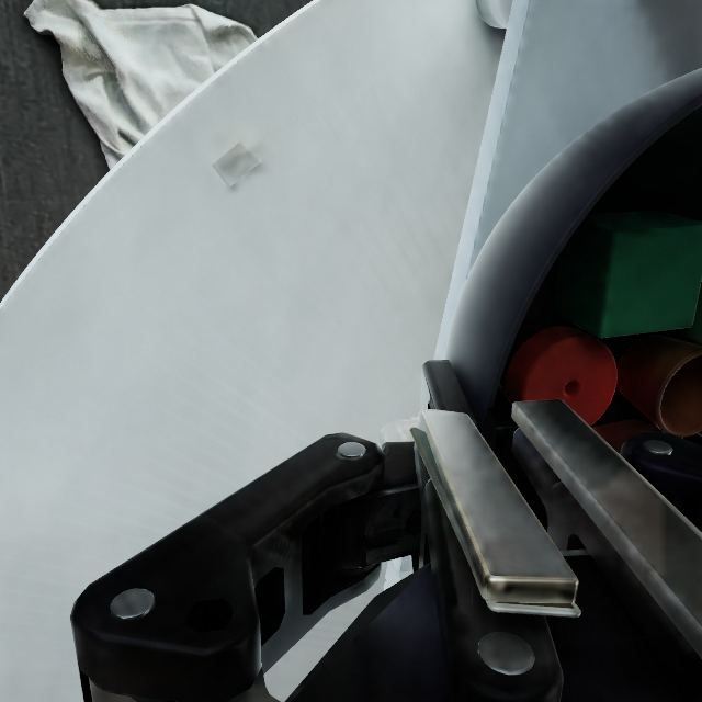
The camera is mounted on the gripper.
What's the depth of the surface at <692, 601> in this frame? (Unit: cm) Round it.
7 cm
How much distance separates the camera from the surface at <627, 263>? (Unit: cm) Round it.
19 cm
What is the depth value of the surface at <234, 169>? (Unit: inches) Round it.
10 in
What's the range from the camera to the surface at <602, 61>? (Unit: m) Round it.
0.20 m
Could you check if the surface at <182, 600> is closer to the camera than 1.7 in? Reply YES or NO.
NO
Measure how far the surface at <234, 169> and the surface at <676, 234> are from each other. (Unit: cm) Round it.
15 cm
